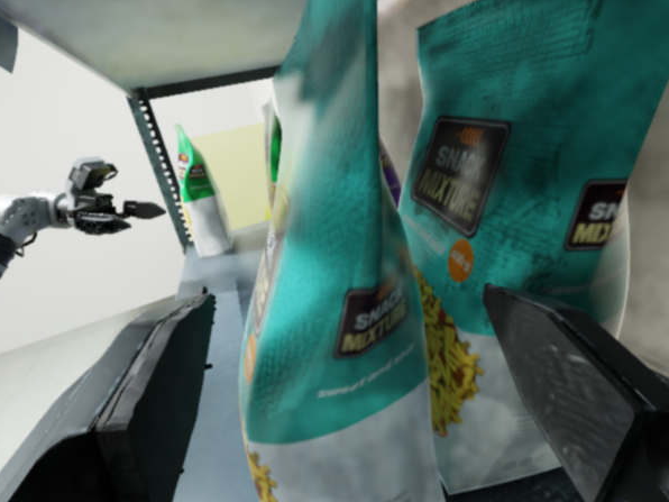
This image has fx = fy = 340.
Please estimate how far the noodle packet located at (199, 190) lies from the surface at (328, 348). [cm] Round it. roughly 65cm
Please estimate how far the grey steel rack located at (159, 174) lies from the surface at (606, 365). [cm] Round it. roughly 89cm
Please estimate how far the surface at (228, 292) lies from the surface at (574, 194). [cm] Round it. roughly 49cm
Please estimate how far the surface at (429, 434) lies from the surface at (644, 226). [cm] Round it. roughly 24cm
